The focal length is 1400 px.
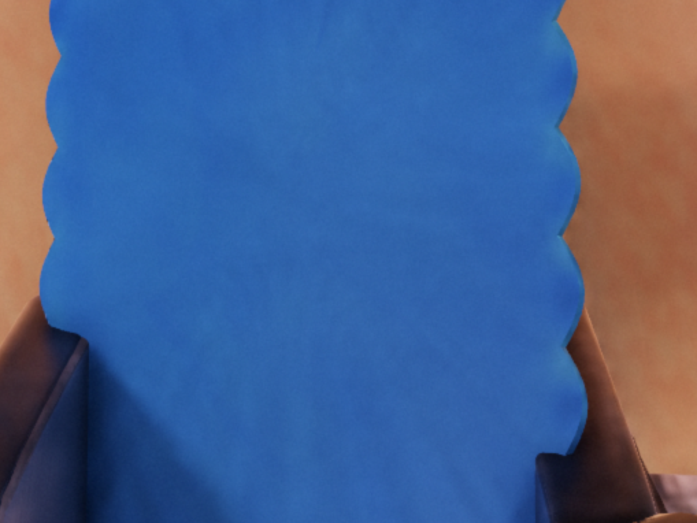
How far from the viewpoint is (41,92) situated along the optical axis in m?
0.197

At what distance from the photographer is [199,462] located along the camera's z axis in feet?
0.349

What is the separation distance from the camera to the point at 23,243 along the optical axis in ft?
0.653

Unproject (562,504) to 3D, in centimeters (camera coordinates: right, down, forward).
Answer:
(1.4, 1.5, 8.9)

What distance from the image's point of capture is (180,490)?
0.107m

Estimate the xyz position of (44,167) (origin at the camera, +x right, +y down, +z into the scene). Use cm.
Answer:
(-4.3, -1.3, 19.7)

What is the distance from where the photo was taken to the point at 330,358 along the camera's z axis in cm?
10.2

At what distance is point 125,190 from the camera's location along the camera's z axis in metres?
0.110

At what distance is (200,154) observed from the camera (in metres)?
0.107

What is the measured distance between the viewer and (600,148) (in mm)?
164

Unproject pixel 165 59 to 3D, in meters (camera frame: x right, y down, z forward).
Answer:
(-0.014, -0.016, 0.109)

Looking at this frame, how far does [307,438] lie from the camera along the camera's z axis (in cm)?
10.2
